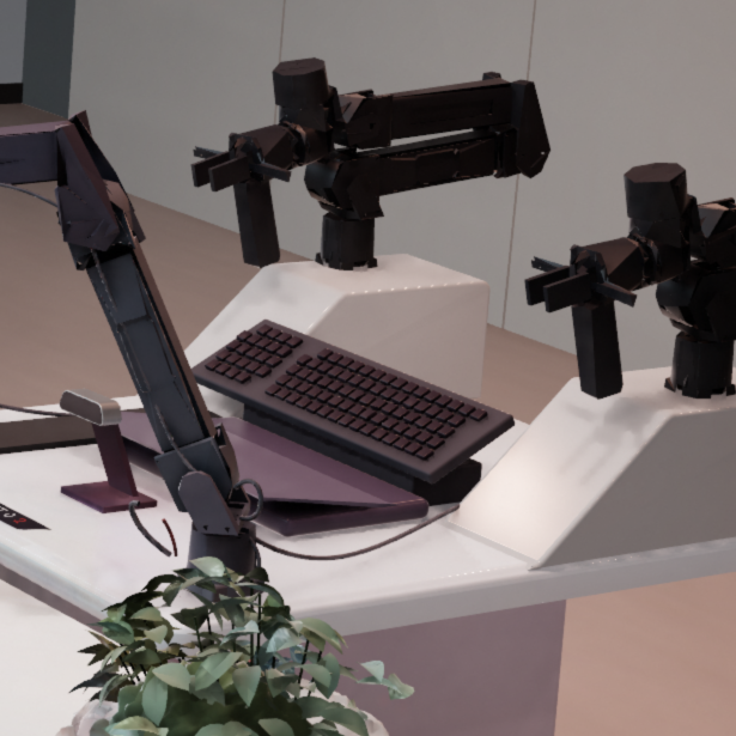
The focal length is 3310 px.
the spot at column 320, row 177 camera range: 3.81 metres.
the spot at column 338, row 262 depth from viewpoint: 3.85 metres.
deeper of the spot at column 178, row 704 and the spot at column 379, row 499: The spot at column 379, row 499.
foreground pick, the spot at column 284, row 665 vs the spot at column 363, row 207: The spot at column 284, row 665.
